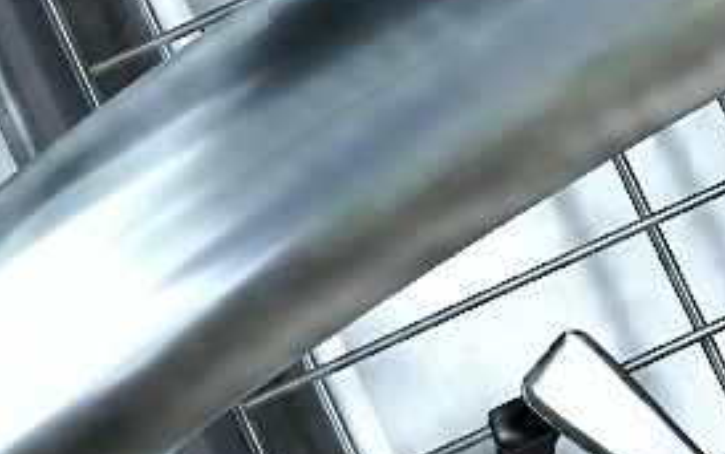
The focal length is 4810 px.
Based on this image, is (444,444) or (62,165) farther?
(444,444)

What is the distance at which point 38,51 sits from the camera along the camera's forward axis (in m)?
1.018

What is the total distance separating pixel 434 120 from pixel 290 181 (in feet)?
0.043

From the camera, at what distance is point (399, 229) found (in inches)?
15.81

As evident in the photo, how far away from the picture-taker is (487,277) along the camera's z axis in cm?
103.7

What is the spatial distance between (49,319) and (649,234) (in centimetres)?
60.7

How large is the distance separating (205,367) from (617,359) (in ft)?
2.060

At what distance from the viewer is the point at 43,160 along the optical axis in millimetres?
415

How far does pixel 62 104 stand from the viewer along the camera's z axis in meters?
1.015

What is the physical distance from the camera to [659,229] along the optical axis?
101.0cm

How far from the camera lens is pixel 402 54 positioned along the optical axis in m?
0.396

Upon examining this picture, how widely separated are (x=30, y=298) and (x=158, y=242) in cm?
1.4

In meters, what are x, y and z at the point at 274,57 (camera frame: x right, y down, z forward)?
(-0.007, -0.014, 0.401)

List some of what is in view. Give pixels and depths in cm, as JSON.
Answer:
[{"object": "curved faucet spout", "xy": [171, 264], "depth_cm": 40.4}]

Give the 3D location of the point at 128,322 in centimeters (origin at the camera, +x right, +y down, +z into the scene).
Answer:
(-2.0, 0.8, 40.7)

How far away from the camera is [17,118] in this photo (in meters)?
0.810
